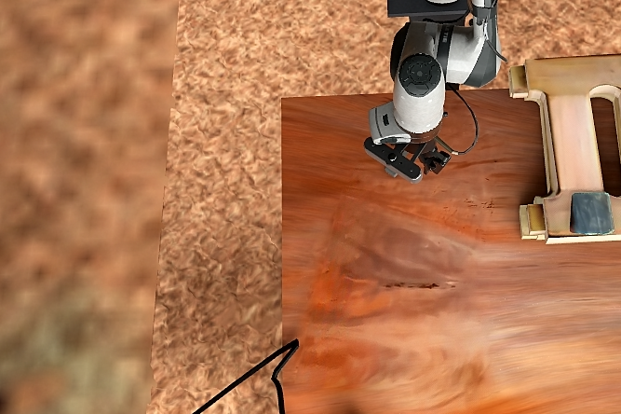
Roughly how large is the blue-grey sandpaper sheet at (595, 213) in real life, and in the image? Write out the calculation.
Real span ≈ 7.8 cm
Endpoints: (570, 213), (612, 213)
Span in the image = 612 - 570 = 42 px
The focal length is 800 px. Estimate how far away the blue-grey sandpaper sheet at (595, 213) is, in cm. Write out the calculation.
Distance = focal length · real span / span in the image = 800 · 7.8 / 42 = 148.6 cm
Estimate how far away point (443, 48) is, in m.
1.336
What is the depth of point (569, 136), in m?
1.616
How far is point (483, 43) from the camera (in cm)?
132.1
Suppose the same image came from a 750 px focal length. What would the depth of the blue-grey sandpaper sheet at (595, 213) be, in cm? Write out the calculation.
Distance = focal length · real span / span in the image = 750 · 7.8 / 42 = 139.3 cm
